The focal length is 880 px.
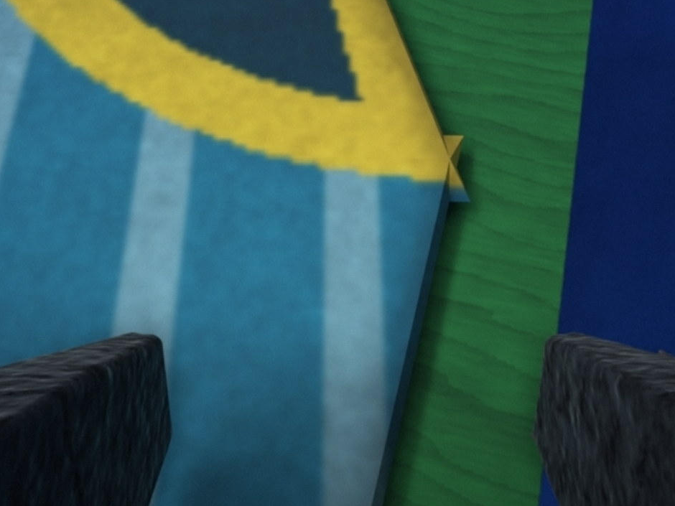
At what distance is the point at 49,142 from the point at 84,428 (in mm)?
66

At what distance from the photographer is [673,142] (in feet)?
0.845

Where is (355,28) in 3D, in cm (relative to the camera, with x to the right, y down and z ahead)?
(0.3, -3.5, 13.8)

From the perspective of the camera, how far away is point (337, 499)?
9.8cm

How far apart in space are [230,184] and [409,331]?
0.033 metres

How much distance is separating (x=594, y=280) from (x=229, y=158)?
0.138 m

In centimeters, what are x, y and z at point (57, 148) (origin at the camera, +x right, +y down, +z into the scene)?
(-3.9, -1.5, 12.3)

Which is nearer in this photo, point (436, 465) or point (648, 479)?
point (648, 479)

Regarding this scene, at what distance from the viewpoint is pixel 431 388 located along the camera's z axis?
110 mm

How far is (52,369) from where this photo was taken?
0.070 meters

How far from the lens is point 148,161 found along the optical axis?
123 mm

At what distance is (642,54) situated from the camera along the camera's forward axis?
277 mm

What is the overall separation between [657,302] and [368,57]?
13.0 centimetres

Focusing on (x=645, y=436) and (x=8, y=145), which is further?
(x=8, y=145)

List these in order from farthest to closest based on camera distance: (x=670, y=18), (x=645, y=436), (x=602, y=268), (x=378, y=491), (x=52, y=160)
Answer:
1. (x=670, y=18)
2. (x=602, y=268)
3. (x=52, y=160)
4. (x=378, y=491)
5. (x=645, y=436)

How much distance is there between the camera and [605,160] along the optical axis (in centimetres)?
25.3

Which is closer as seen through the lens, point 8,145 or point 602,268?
point 8,145

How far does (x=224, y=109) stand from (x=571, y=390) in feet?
0.227

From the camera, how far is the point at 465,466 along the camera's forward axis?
10.5cm

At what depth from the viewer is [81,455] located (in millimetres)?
69

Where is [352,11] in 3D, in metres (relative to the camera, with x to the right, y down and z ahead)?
(0.002, -0.039, 0.140)

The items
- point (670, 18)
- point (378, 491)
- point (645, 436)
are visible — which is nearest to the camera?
point (645, 436)
